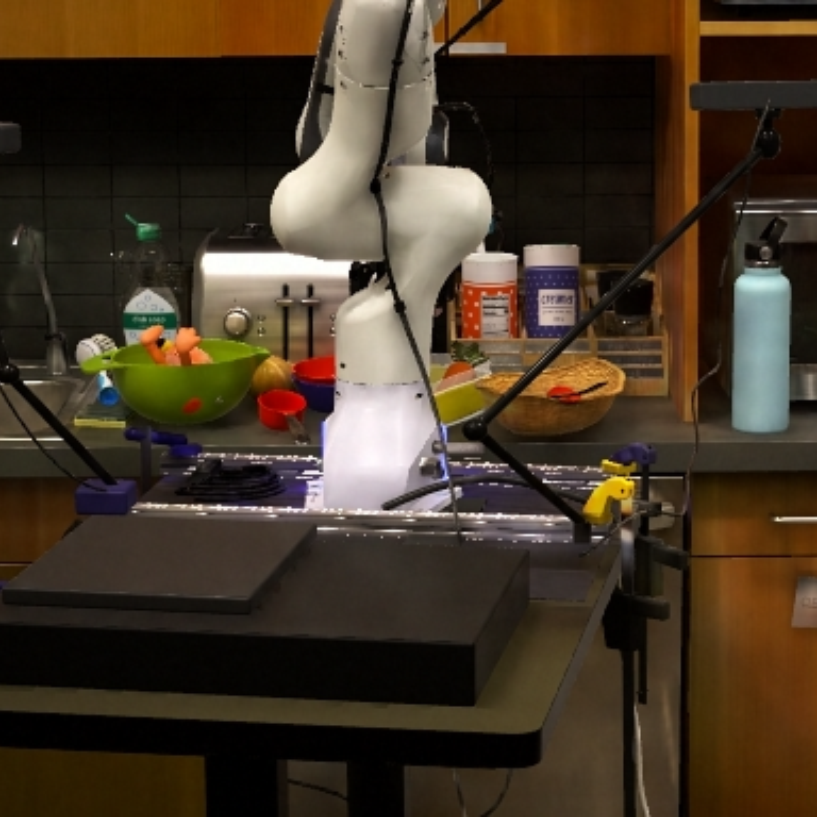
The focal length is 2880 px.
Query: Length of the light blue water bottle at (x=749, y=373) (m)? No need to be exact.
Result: 0.2 m.
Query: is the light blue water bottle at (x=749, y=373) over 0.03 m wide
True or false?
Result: True.
